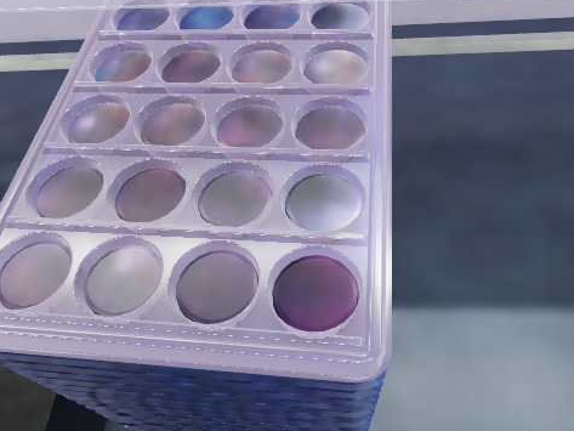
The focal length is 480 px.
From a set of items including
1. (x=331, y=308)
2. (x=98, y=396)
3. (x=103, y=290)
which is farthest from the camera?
(x=98, y=396)

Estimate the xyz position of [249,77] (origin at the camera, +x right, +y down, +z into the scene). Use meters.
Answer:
(-0.037, -0.136, 0.478)

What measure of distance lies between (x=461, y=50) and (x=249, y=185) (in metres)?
1.004

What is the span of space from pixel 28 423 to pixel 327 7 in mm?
767

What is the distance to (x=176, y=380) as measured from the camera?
1.207 feet

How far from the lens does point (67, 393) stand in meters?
0.462

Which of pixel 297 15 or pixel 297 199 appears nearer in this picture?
pixel 297 199

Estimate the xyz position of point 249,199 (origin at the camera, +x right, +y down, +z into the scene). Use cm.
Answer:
(-3.1, -1.3, 39.3)

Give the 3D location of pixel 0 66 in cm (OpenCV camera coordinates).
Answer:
(-77.9, -40.5, 132.3)

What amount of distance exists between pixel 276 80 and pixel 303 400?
0.296m

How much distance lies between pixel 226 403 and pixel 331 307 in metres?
0.161

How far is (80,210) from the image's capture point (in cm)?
40.2

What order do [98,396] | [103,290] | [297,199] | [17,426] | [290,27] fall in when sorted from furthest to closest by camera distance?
1. [17,426]
2. [290,27]
3. [98,396]
4. [297,199]
5. [103,290]

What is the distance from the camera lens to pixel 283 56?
491 millimetres

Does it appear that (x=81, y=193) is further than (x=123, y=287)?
Yes

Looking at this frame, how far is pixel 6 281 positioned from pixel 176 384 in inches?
6.12

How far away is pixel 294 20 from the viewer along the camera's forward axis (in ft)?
1.719

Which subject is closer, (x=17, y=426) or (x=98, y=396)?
(x=98, y=396)

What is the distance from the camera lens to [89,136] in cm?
45.1

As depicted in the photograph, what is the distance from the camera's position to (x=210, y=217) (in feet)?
1.267

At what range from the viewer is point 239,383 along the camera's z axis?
362 millimetres

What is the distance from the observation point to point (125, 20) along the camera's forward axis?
1.811 ft

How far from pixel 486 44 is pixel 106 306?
1.149 m
